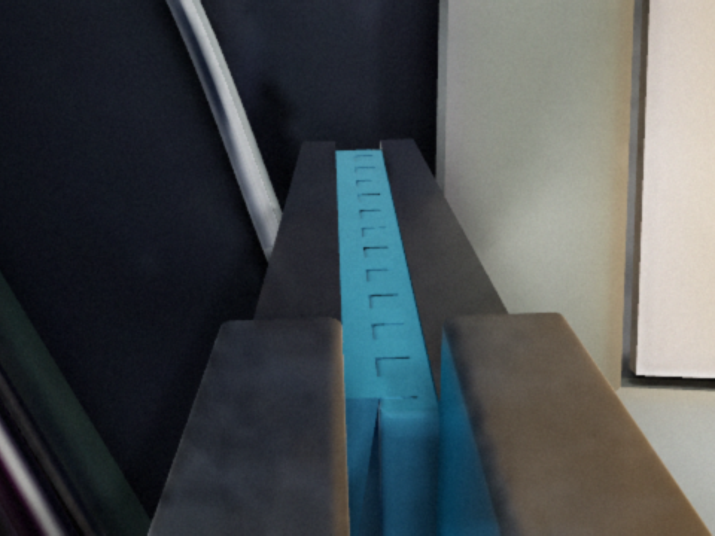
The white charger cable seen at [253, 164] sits 9.9 centimetres from the camera.
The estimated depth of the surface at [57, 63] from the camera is 10.8 centimetres.
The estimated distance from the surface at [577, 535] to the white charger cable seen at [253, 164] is 8.0 centimetres.
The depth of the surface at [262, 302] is 5.1 centimetres.
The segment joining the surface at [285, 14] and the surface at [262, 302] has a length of 6.3 centimetres.
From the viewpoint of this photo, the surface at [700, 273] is 8.2 centimetres away.
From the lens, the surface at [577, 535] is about 2.5 centimetres away.
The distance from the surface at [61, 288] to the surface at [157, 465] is 2.8 centimetres.
